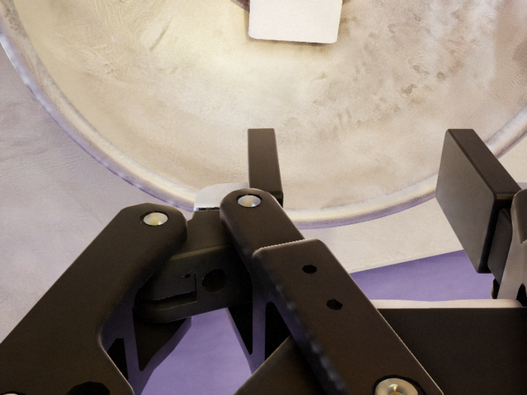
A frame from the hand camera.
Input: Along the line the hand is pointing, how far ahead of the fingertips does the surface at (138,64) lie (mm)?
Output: 86 mm
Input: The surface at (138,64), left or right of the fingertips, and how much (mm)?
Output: left: 72 mm
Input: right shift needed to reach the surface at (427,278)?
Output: yep
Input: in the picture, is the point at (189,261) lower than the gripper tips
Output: yep
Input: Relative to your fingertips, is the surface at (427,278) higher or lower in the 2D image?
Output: lower
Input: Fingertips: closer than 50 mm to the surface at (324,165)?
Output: nope
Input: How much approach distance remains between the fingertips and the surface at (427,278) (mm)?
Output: 122 mm
